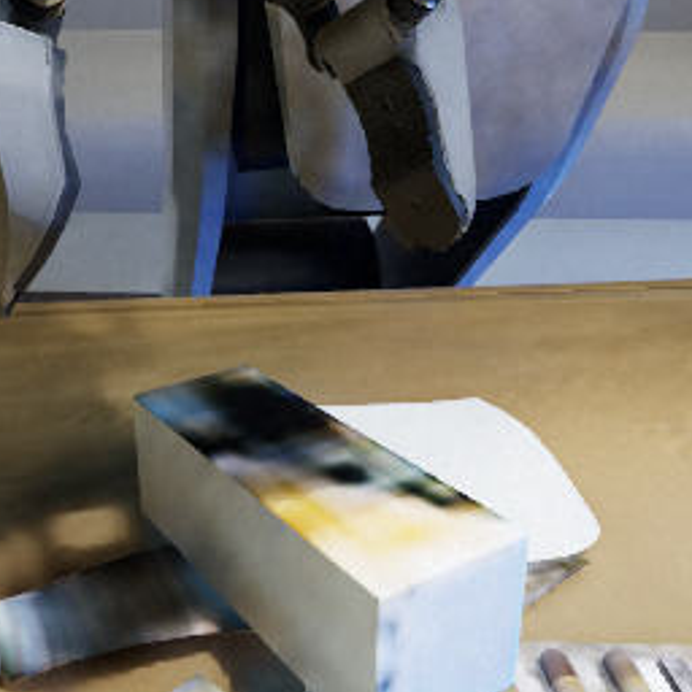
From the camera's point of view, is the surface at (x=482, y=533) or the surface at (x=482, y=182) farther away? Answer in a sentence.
I'd go with the surface at (x=482, y=182).
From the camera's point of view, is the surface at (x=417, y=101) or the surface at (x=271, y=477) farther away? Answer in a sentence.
I'd go with the surface at (x=271, y=477).
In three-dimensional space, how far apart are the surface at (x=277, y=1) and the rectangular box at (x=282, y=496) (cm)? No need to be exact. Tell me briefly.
Close to 11 centimetres.
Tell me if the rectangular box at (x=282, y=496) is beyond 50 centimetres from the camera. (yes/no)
no
